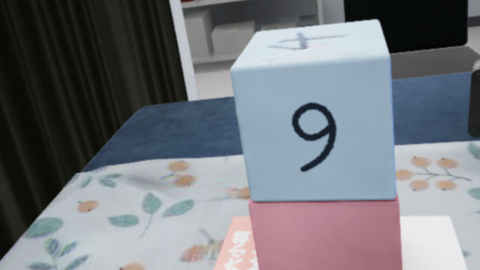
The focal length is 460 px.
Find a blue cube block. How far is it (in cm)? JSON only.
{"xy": [302, 77], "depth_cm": 19.8}
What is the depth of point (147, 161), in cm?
52.6
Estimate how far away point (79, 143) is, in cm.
85.1
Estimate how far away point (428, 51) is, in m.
1.623
